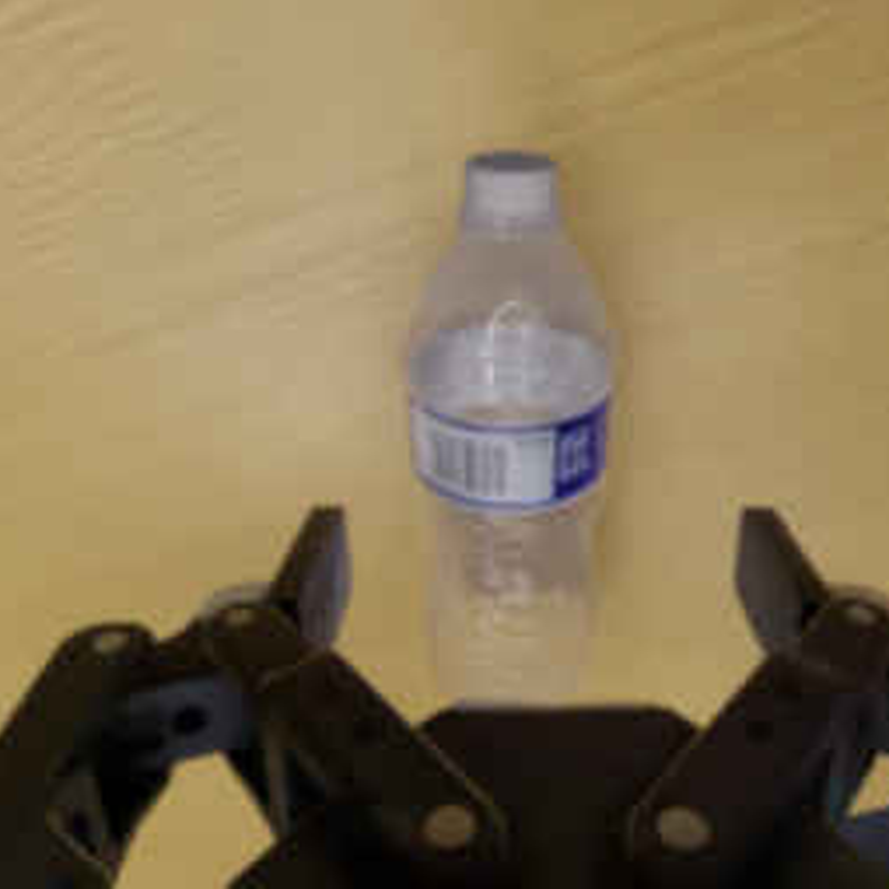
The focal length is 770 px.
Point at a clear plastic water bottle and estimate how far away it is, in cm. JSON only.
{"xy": [533, 306], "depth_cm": 20.9}
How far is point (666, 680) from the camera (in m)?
0.367
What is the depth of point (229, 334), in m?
0.273
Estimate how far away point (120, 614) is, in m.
0.341
